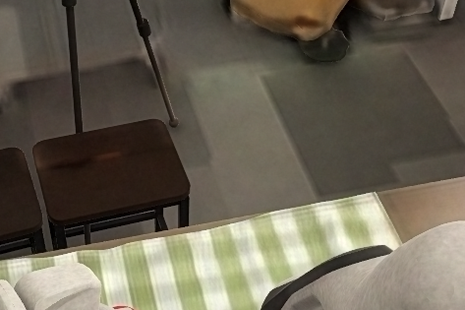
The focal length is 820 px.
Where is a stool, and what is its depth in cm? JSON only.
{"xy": [135, 178], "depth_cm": 174.5}
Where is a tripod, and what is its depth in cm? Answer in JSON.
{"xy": [70, 4], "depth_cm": 177.9}
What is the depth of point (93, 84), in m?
2.663
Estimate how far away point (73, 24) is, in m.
1.808
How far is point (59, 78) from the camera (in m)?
2.686
